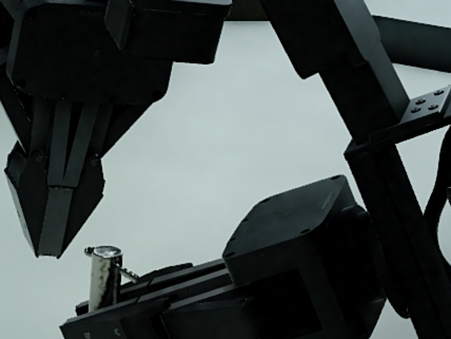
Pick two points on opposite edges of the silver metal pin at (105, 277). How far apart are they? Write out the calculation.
Physical span ≈ 2.7 cm
Edge pixels: (104, 307), (108, 246)
Span in pixels = √((108 - 104)² + (307 - 246)²) = 61 px
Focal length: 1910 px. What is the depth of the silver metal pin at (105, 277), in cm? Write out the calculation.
Distance = focal length · physical span / span in pixels = 1910 · 2.7 / 61 = 84.5 cm
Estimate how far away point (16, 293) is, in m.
1.158
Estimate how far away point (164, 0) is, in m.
0.790
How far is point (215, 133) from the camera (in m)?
1.414
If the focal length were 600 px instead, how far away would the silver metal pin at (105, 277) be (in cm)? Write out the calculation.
Distance = focal length · physical span / span in pixels = 600 · 2.7 / 61 = 26.6 cm
